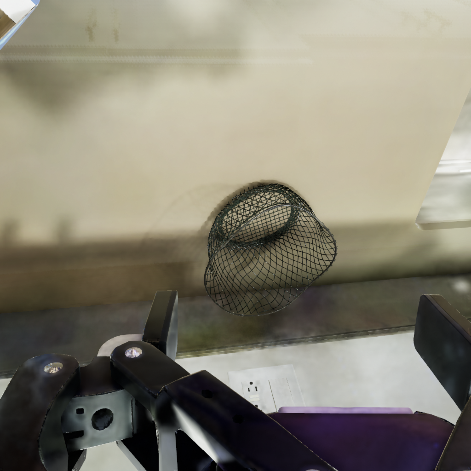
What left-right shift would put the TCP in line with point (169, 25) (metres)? 0.084 m to the left
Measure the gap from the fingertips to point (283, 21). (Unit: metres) ~0.443 m
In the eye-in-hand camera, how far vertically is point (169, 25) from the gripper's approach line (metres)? 0.150 m up
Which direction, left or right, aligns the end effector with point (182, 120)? left
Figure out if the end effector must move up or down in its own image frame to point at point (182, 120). up
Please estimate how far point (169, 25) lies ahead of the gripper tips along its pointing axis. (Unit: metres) ~0.394 m
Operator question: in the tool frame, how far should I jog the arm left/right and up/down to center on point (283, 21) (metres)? 0.048 m to the right, 0.157 m up
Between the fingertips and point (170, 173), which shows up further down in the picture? the fingertips
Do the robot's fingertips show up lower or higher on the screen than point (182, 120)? lower
